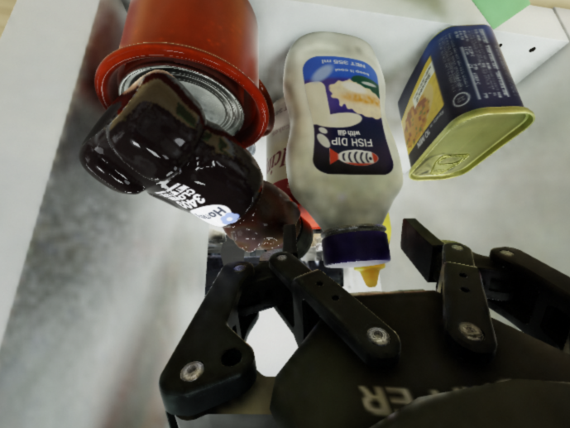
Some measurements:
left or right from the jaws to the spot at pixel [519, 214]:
Right.
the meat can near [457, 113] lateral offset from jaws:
Right: 0.076 metres.
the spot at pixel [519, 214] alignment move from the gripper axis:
Right: 0.182 metres / down: 0.018 metres.
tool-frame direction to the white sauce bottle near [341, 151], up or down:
Up.
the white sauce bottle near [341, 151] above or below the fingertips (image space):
Above.
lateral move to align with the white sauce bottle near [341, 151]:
Left: 0.005 metres.
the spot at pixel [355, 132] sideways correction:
Right: 0.006 metres.
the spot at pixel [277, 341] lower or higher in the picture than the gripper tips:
Lower.
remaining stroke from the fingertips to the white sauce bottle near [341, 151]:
0.007 metres.
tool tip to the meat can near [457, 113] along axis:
0.025 metres.
